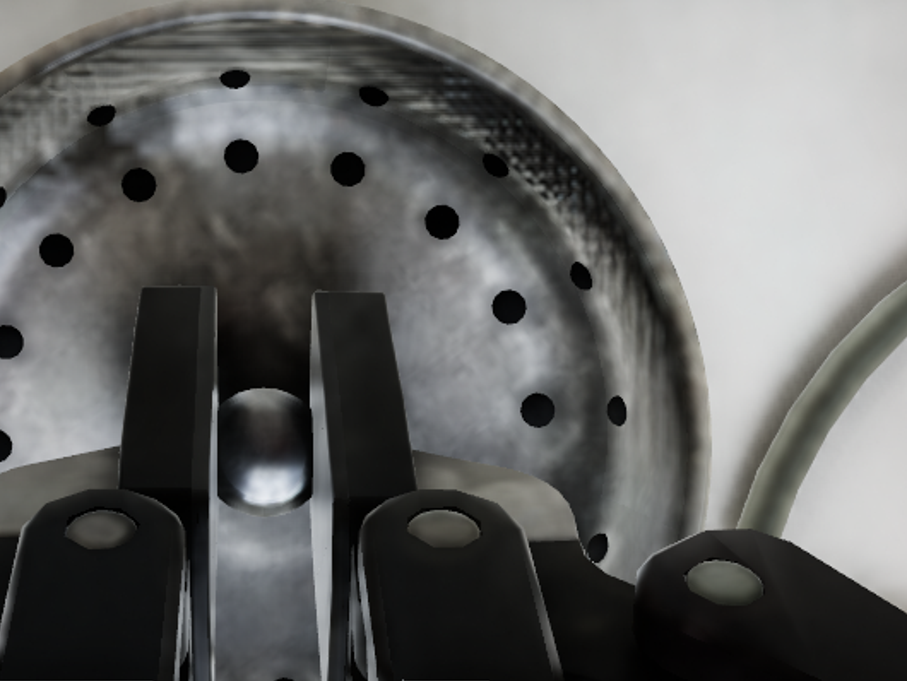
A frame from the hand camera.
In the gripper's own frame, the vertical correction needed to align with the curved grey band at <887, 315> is 0.4 in down.
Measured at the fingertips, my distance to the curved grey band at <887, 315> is 3.1 in.
